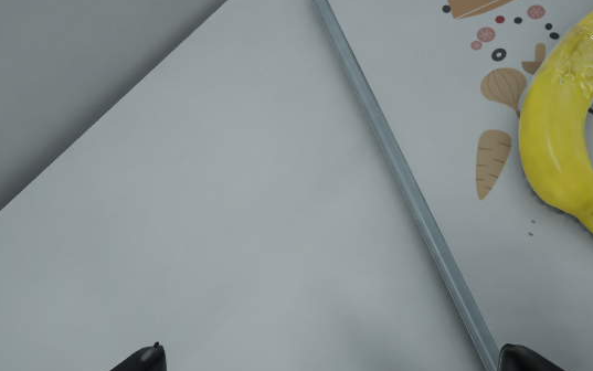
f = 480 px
[request] What distance is there between the spot at column 50, row 356 and the spot at column 463, row 84? Measure in m.
[reply] 0.332 m
[request] dist the spot at column 243, row 272 to the spot at column 317, row 215? Measure in m.
[reply] 0.062 m
[request] Quick one: depth of the spot at column 36, row 232? Measure in m.
[reply] 0.364 m
